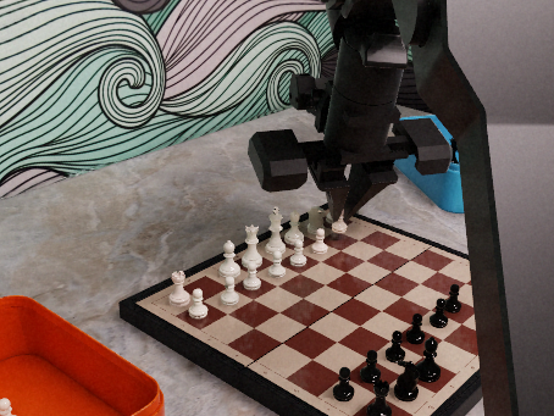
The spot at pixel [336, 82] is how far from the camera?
Roughly 624 mm.
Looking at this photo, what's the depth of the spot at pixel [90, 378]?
Roughly 546 mm.
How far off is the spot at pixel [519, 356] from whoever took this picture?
The spot at pixel [519, 356] sits about 273 mm away.
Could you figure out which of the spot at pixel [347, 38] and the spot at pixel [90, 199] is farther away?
Probably the spot at pixel [90, 199].
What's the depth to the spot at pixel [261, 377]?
Roughly 546 mm.
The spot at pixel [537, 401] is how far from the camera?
269 mm or so.
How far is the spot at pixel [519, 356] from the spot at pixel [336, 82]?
That's roughly 389 mm.
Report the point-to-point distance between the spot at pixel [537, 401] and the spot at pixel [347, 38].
Estimated: 389 mm.
